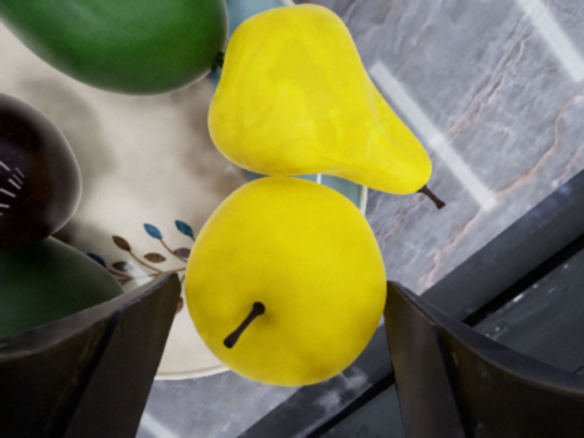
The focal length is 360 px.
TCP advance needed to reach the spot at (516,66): 8.7 centimetres
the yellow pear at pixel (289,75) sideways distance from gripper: right: 0.3 centimetres
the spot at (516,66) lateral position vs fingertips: right: 10.7 centimetres
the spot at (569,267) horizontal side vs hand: right
